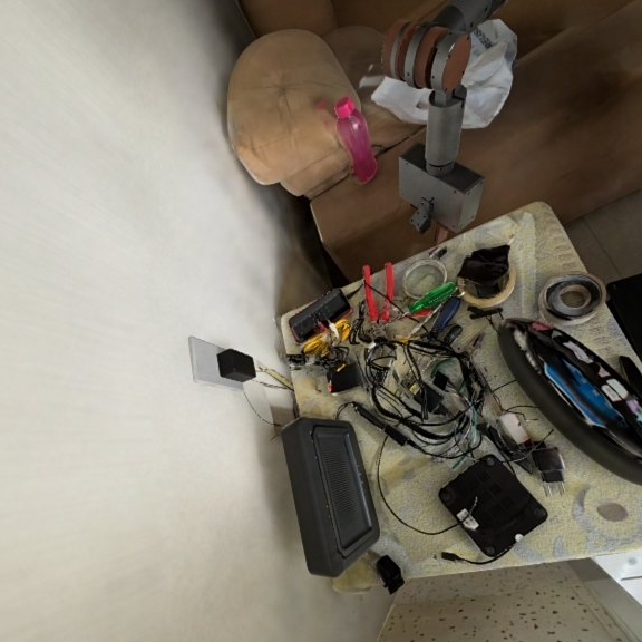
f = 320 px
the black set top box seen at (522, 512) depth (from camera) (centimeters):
53.2
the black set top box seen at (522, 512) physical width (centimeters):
12.7
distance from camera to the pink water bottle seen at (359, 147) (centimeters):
89.3
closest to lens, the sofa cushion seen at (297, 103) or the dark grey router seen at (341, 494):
dark grey router
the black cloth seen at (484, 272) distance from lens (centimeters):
63.4
